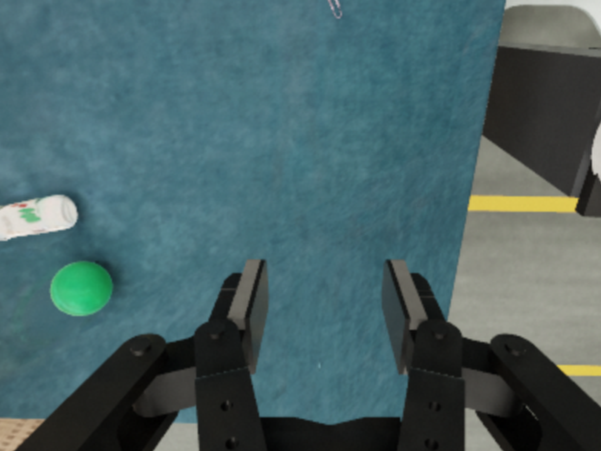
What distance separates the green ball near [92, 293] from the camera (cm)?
~47 cm.
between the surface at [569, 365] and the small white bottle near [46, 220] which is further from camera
The surface at [569, 365].
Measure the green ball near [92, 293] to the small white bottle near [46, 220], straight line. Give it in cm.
~9 cm.
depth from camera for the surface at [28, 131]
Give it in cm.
~45 cm.
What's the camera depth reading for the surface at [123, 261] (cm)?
~51 cm.
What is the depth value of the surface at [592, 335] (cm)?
~140 cm.
